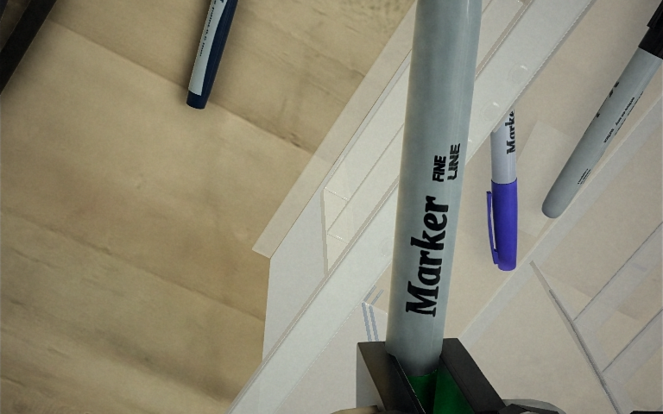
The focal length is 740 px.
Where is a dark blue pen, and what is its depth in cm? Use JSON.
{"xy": [205, 72], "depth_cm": 30.5}
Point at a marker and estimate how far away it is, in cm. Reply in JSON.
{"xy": [437, 165], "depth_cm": 13.2}
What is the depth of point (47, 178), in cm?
33.2
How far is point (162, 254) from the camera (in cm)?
35.4
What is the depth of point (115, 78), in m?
0.313
